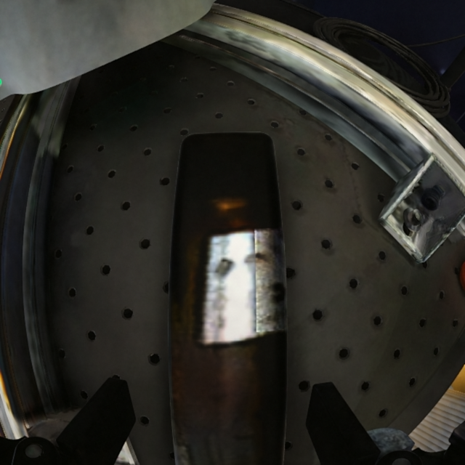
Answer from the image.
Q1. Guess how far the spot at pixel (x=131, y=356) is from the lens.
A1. 96 millimeters.

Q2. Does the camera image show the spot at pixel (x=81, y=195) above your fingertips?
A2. Yes.

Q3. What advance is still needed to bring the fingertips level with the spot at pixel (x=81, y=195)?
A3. Approx. 49 millimeters.

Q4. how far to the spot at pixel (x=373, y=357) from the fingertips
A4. It measures 81 millimeters.

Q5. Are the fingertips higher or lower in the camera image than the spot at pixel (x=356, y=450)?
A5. In the camera image, the fingertips appear higher than the spot at pixel (x=356, y=450).

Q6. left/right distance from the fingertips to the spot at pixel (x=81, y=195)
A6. That's 86 millimeters left.

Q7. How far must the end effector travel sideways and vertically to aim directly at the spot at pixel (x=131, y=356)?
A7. Slide 44 millimeters left and 2 millimeters up.

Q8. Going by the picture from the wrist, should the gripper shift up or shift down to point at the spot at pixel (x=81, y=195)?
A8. Camera frame says up.

